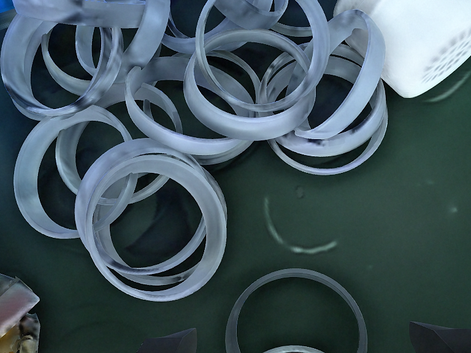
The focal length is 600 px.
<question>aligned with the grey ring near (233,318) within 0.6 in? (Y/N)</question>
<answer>N</answer>
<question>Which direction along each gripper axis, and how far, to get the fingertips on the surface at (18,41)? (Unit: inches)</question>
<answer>Shift 5.3 in to the left, 4.7 in up and 2.6 in forward.</answer>
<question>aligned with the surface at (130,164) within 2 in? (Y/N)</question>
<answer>N</answer>
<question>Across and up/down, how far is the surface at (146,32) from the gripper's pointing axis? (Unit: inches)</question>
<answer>In gripper coordinates, pointing the fingers straight at the surface at (146,32) calls for a shift of 2.7 in to the left and 4.8 in up.</answer>
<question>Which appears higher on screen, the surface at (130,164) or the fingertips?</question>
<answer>The surface at (130,164) is higher in the picture.</answer>
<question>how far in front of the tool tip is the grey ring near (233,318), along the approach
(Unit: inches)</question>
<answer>I'd say 1.1 in.</answer>
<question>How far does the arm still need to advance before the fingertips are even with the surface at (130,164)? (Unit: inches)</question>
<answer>The surface at (130,164) is 1.0 in ahead.</answer>
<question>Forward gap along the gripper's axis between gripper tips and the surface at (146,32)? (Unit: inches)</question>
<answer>Around 2.0 in to go.</answer>
